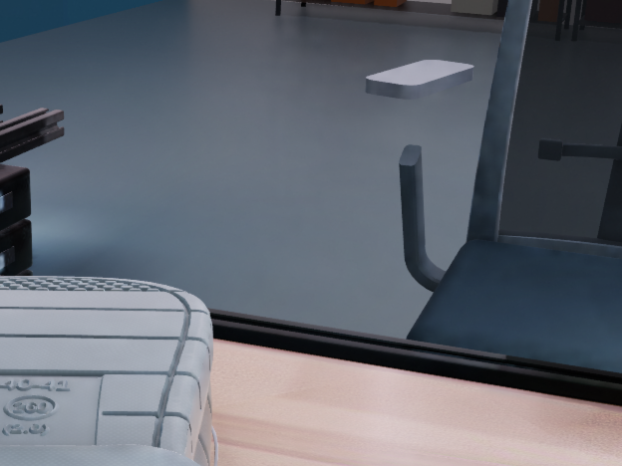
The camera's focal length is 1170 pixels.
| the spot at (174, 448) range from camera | 0.33 m |
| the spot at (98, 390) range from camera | 0.36 m |
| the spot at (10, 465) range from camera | 0.30 m |
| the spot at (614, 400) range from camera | 0.51 m |
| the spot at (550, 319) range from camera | 1.57 m |
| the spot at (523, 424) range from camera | 0.48 m |
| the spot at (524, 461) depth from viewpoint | 0.45 m |
